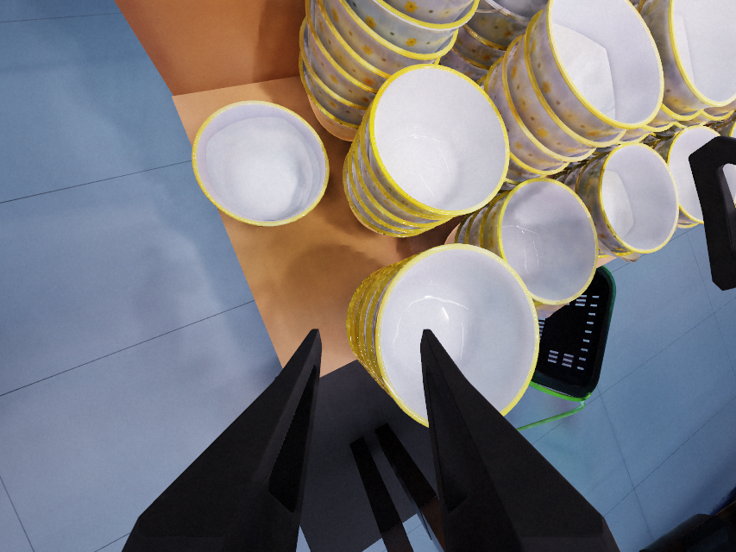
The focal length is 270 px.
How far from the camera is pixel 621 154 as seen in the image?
0.294 m

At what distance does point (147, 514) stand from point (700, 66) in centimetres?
49.5

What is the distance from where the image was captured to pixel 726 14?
0.782 ft

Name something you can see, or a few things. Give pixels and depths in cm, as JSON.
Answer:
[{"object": "bowl", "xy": [414, 120], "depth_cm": 24.9}]

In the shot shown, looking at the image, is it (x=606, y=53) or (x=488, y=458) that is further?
(x=606, y=53)

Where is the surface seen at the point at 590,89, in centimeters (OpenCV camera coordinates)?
(20.4, -17.0, 24.0)

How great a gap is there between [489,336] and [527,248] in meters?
0.148

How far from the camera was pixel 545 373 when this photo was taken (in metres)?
1.101

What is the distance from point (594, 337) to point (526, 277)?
1024mm

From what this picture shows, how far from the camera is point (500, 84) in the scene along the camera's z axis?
219mm

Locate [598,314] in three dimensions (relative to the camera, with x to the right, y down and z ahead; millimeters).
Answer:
(904, 152, 1028)

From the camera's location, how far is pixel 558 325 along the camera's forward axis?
1.153 meters

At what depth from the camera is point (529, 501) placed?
53 millimetres

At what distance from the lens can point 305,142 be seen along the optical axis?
27.9cm

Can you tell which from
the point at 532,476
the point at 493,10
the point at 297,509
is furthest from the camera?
the point at 493,10

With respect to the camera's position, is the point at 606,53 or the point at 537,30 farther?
the point at 606,53

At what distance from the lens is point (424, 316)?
22.6cm
